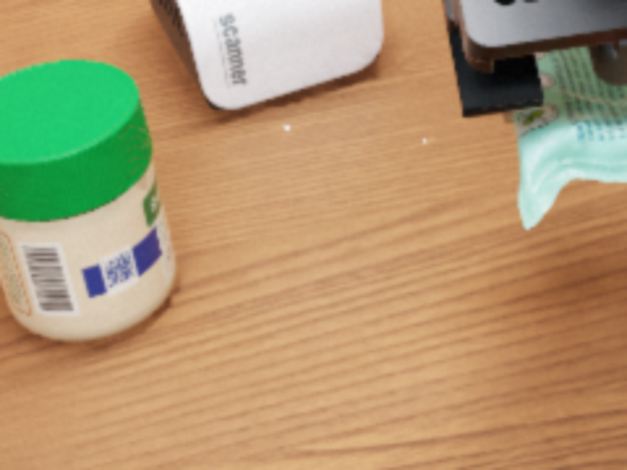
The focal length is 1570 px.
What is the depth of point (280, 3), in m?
0.663
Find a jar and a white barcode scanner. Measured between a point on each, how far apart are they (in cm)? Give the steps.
Jar: pixel (56, 259), depth ≈ 54.8 cm
White barcode scanner: pixel (252, 27), depth ≈ 66.2 cm
Gap in the image plane ≈ 11.5 cm
Depth gap = 66.2 − 54.8 = 11.4 cm
Distance = √(gap in the image plane² + depth gap²) = √(11.5² + 11.4²) = 16.2 cm
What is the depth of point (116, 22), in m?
0.771
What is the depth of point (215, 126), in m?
0.682
